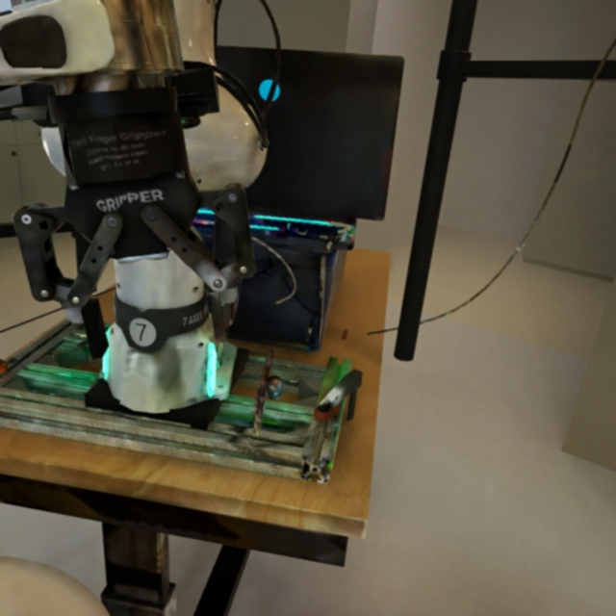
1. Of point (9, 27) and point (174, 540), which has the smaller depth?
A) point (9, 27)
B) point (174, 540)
A
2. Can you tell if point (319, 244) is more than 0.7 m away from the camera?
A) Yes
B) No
A
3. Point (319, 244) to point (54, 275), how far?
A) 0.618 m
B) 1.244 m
A
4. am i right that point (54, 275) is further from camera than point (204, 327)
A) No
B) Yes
A
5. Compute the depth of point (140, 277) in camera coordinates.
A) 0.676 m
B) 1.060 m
A
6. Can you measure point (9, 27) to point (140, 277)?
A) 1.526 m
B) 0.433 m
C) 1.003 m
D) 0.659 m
B
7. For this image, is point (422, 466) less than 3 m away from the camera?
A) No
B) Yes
B
